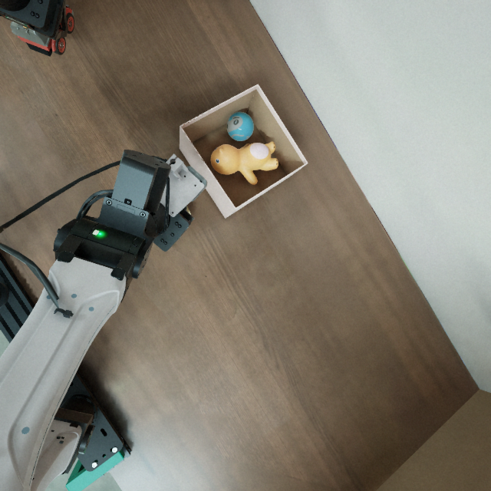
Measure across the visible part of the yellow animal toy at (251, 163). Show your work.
Actual size ≈ 13.6 cm
Edge pixels: (212, 166), (278, 162)
Apparent size = √((278 - 212)² + (166 - 162)²) = 66 px
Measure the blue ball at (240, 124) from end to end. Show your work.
Actual size ≈ 5.7 cm
Edge pixels: (240, 112), (240, 140)
Apparent size = 140 - 112 = 28 px
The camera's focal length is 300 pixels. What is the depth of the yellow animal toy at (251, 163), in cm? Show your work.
Depth = focal length × actual size / apparent size = 300 × 13.6 / 66 = 61.8 cm
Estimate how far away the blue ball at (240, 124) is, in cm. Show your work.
Depth = focal length × actual size / apparent size = 300 × 5.7 / 28 = 61.1 cm
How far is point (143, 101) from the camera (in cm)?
64.1
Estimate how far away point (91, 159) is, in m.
0.608
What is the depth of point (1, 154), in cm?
57.3
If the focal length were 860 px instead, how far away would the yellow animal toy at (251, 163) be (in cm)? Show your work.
Depth = focal length × actual size / apparent size = 860 × 13.6 / 66 = 177.2 cm
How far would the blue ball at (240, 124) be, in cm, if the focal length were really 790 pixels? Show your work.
Depth = focal length × actual size / apparent size = 790 × 5.7 / 28 = 160.8 cm
